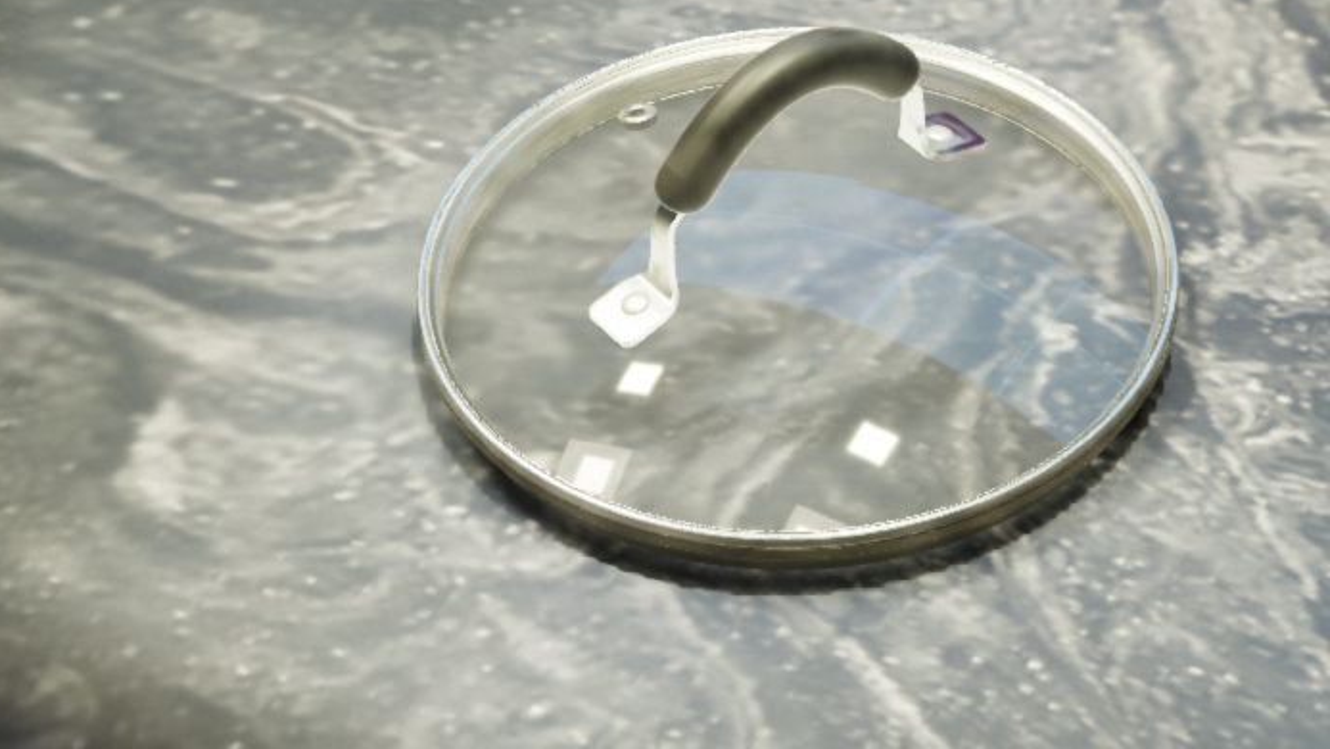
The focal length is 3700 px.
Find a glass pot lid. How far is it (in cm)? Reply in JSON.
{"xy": [939, 335], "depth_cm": 78.2}
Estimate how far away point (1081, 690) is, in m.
0.740
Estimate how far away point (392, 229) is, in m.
0.855
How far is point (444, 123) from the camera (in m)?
0.881
